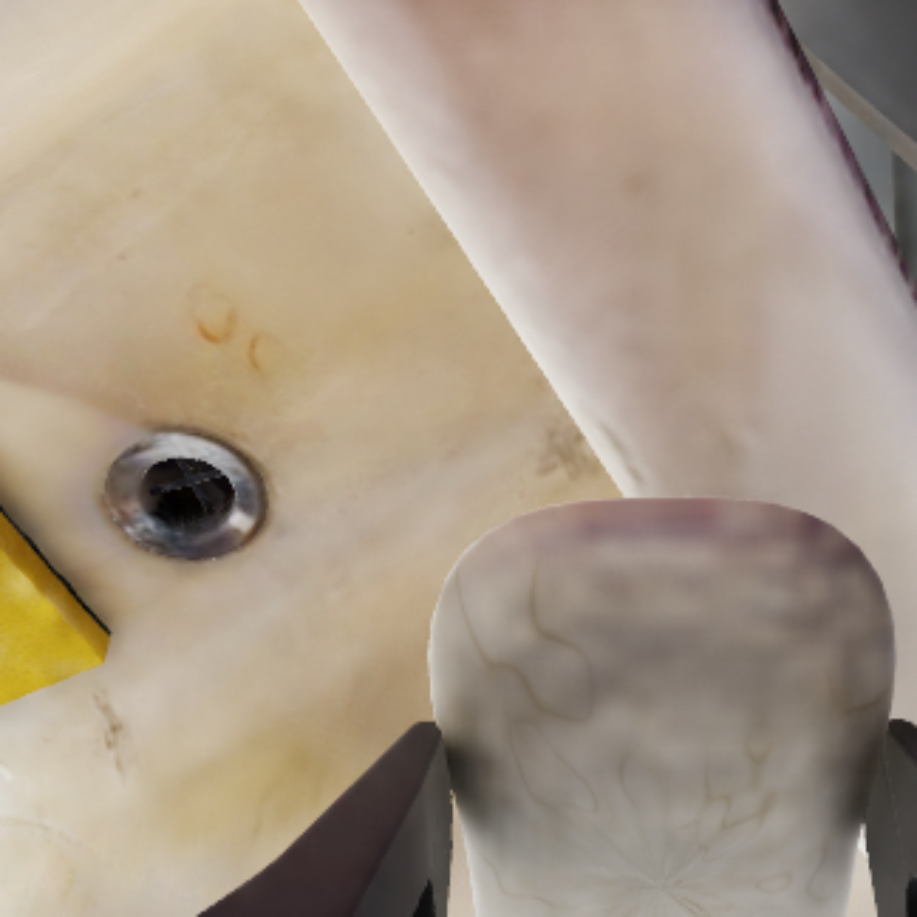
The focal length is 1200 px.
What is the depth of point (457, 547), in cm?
48.4
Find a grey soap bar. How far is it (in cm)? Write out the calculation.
Pixel: (615, 771)
Edges: (447, 766), (877, 766)
Size in pixels = 877 − 447 = 430 px
Real size ≈ 3.9 cm
Depth = focal length × real size / size in pixels = 1200 × 3.9 / 430 = 10.9 cm
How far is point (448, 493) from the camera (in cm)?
48.8
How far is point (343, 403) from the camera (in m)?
0.47
